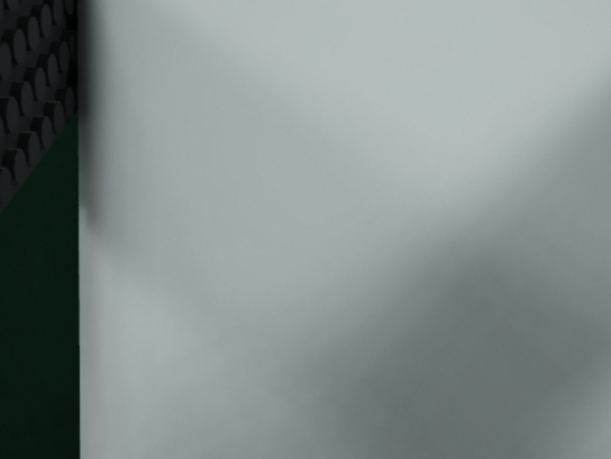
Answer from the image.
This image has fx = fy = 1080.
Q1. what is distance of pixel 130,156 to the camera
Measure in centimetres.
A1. approx. 10.7cm

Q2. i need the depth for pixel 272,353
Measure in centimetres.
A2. approx. 10.7cm

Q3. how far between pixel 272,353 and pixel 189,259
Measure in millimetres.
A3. approx. 12mm

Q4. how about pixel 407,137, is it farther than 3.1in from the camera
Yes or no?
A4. yes

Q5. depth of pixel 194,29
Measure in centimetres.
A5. approx. 10.5cm

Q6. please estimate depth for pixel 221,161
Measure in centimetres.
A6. approx. 10.6cm

